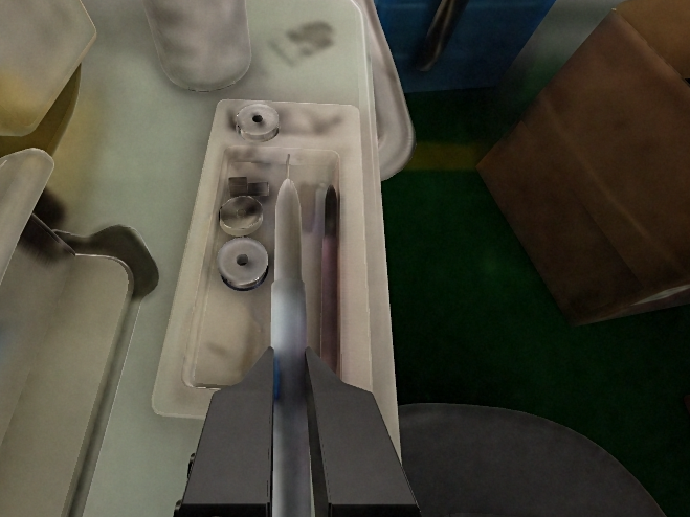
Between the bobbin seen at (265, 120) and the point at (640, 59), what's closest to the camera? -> The bobbin seen at (265, 120) is closer.
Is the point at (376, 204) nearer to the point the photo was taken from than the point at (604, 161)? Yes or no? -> yes
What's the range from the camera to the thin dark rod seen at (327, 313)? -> Depth: 16.7 cm.
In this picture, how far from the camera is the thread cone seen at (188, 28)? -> That's 17.6 cm.
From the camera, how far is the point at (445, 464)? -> I'd say 58.9 cm.
